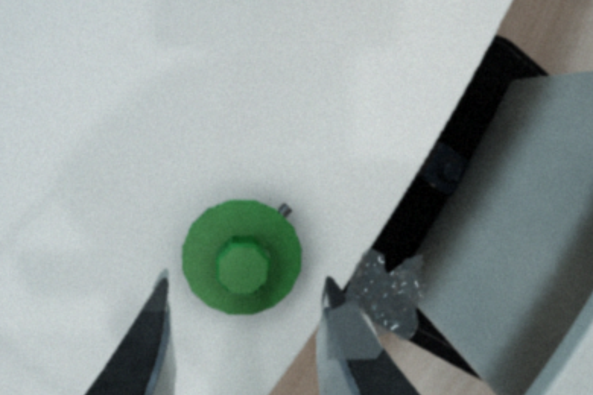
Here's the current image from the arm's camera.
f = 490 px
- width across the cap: 38 millimetres.
